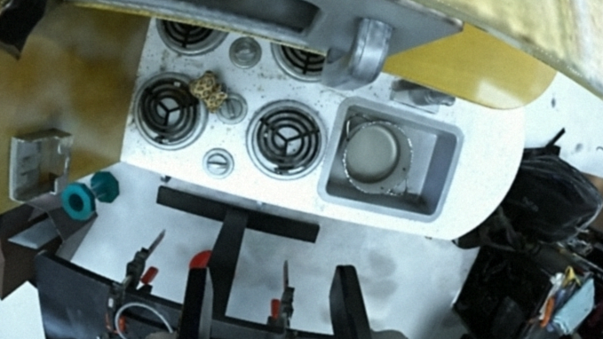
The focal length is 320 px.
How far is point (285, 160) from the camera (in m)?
0.525
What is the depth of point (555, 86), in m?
1.012
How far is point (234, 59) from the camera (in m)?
0.516
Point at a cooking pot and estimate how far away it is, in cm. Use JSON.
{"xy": [376, 169], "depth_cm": 59.0}
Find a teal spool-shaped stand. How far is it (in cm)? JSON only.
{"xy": [82, 203], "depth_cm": 100.1}
